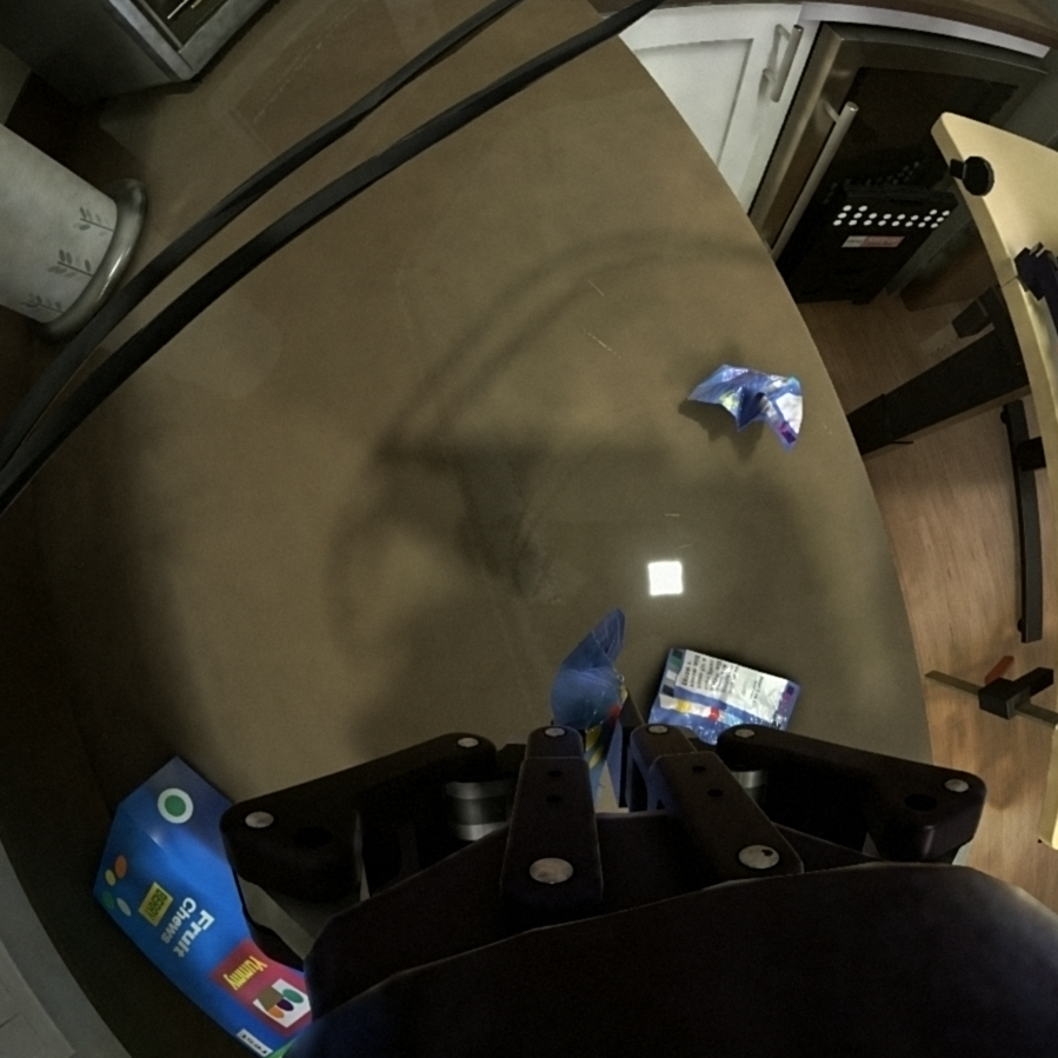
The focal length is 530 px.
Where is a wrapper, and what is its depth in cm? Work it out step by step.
Location: (586, 669)
Edges: (550, 696), (619, 713)
Size in pixels = sqrt((619 - 550)^2 + (713 - 696)^2) = 71 px
Physical size ≈ 1.8 cm
Distance = focal length * physical size / size in pixels = 530 * 1.8 / 71 = 13.4 cm
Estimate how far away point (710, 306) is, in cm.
27.1
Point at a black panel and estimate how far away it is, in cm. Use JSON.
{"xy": [838, 267], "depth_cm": 93.4}
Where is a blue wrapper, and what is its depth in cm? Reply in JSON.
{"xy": [779, 405], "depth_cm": 21.9}
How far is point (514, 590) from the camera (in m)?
0.275
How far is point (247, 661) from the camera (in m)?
0.289
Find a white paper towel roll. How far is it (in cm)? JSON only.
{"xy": [44, 248], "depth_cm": 24.2}
